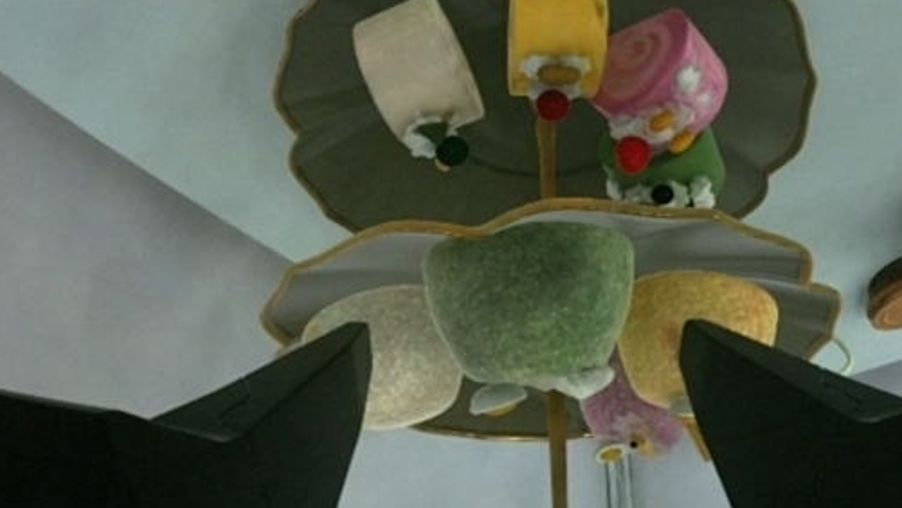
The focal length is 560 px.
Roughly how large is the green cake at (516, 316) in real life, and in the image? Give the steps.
Actual span ≈ 4.8 cm
Endpoints: (438, 331), (631, 296)
Span in the image = √((631 - 438)² + (331 - 296)²) = 196 px
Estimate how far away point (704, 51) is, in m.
0.201
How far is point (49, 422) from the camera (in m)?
0.037
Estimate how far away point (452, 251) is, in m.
0.129
